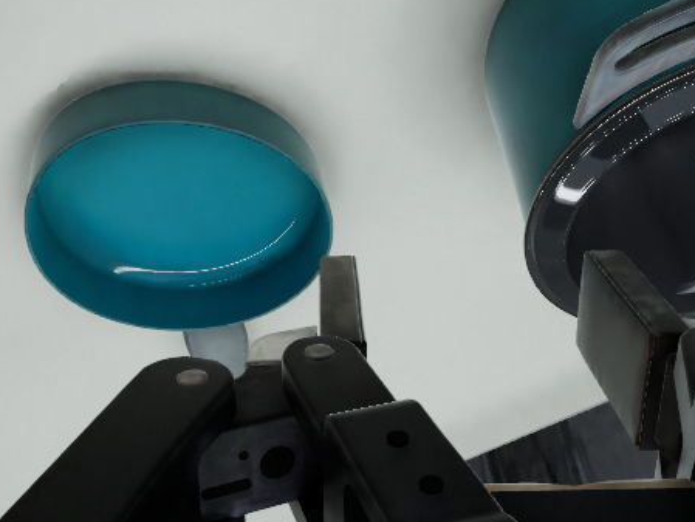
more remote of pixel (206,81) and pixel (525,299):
pixel (525,299)
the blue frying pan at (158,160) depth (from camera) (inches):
12.7
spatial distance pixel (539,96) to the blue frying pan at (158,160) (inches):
5.8
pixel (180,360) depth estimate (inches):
4.8
